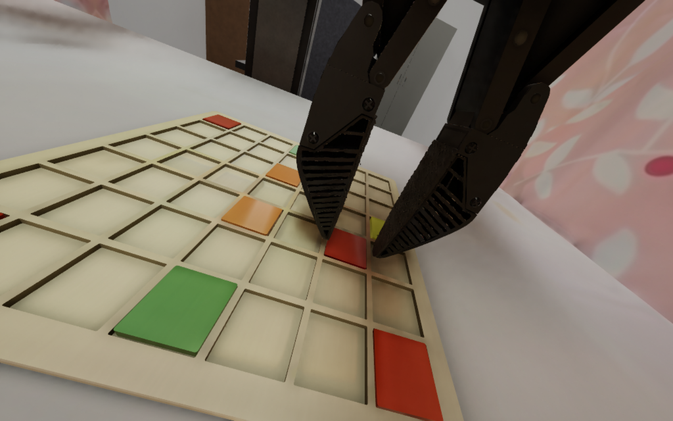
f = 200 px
Point column 303, row 387 closer than 40 millimetres to the lens?
Nope
Point column 310, row 195 closer than 61 millimetres to the lens?
Nope
The orange tile at column 253, row 210 closer than 300 millimetres to the lens?
Yep
Point column 574, row 337 closer than 80 millimetres to the lens?
Nope
Point column 348, row 256 closer than 50 millimetres to the lens?
Nope
